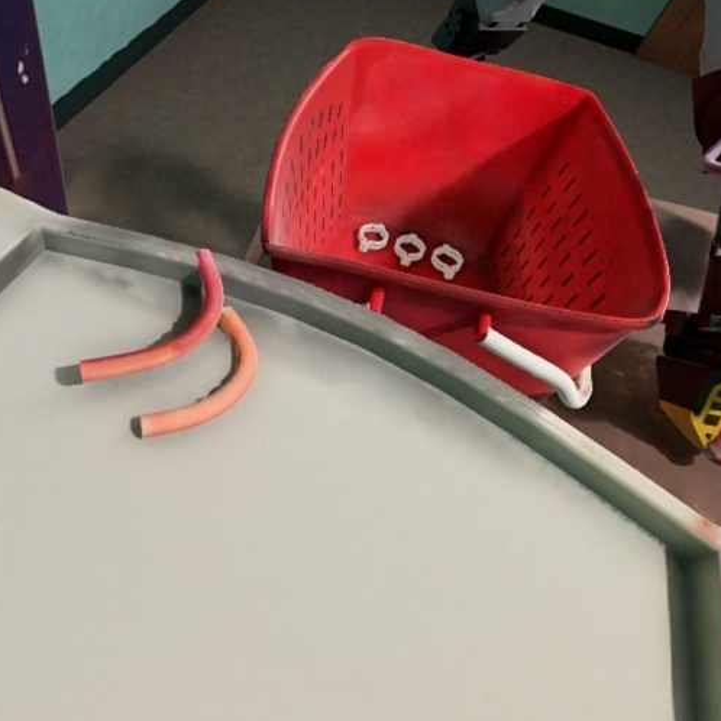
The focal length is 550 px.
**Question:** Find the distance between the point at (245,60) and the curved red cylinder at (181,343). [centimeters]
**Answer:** 203.4 cm

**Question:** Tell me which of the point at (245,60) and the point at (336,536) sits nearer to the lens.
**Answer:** the point at (336,536)

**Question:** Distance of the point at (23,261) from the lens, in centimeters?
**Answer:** 15.6 cm

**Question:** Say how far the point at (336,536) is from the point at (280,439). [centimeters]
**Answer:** 2.9 cm

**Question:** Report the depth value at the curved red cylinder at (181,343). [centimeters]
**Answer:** 14.9 cm

